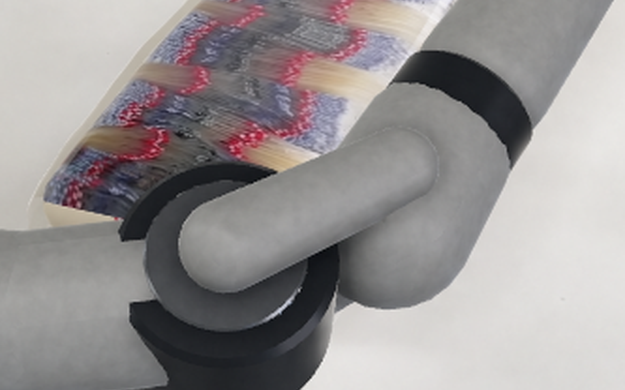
[INFO] estimated depth of point x=151, y=79: 1.182 meters
[INFO] more remote of point x=214, y=0 and point x=443, y=282: point x=214, y=0
[INFO] point x=269, y=120 distance from lens: 1.118 meters
[INFO] point x=370, y=240 camera range: 0.600 meters
[INFO] distance camera to point x=92, y=182: 1.119 meters
[INFO] viewer distance to point x=184, y=180: 0.605 meters
[INFO] distance between point x=92, y=182 and point x=269, y=120: 0.137 meters
